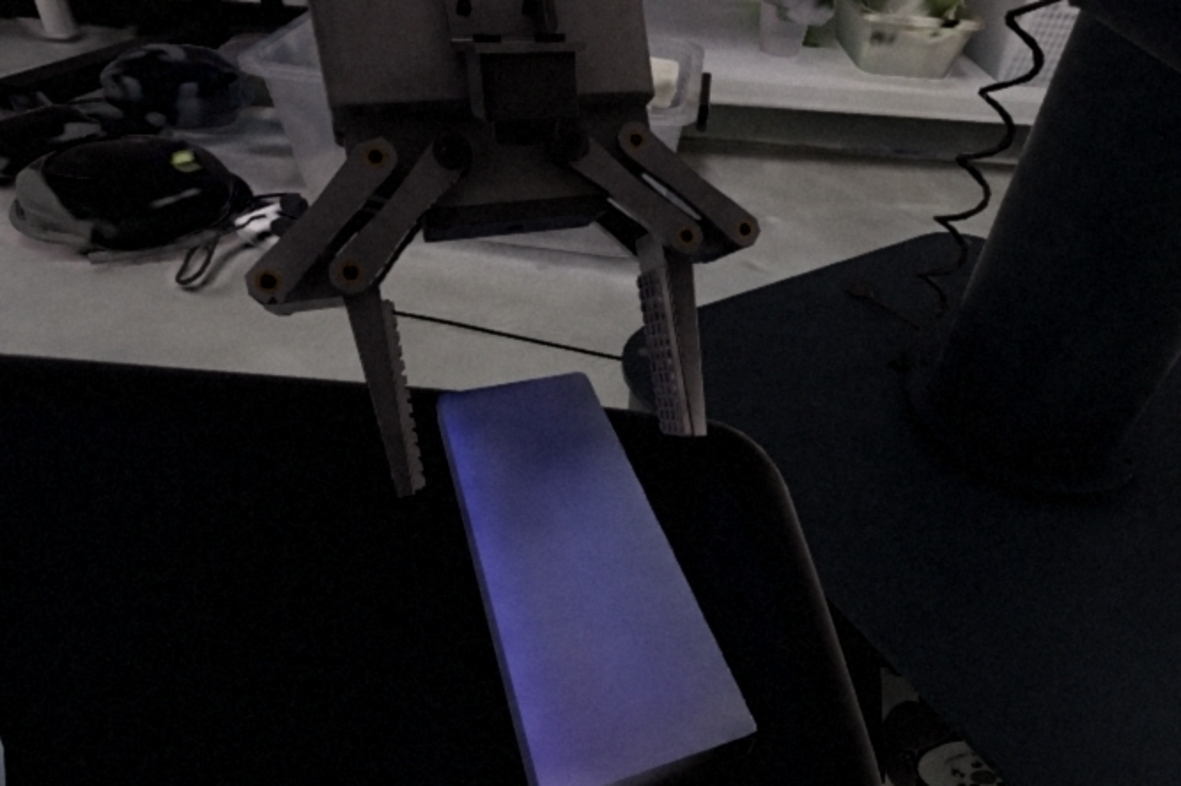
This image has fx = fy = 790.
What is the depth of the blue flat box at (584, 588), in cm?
22.5
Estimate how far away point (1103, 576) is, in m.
0.55
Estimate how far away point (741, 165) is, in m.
1.65
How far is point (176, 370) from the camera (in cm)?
30.6
